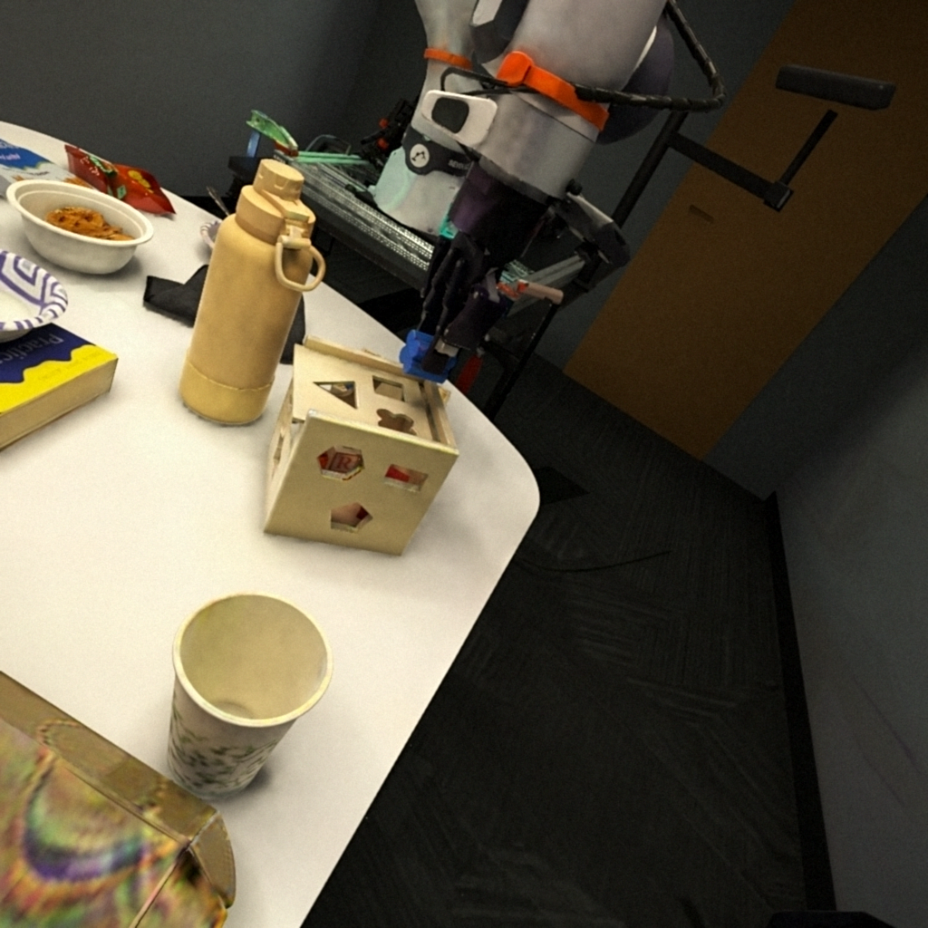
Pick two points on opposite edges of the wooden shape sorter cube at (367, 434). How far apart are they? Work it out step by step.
Actual span ~ 19.6 cm
Endpoints: (338, 545), (387, 359)
Span in pixels = sqrt((387 - 338)**2 + (545 - 359)**2) = 192 px
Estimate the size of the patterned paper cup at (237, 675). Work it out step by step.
Actual span ~ 12.1 cm
Endpoints: (166, 760), (298, 604)
Span in pixels = sqrt((298 - 166)**2 + (760 - 604)**2) = 204 px
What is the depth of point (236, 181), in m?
1.161
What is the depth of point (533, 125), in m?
0.447
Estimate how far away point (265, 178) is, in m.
0.562
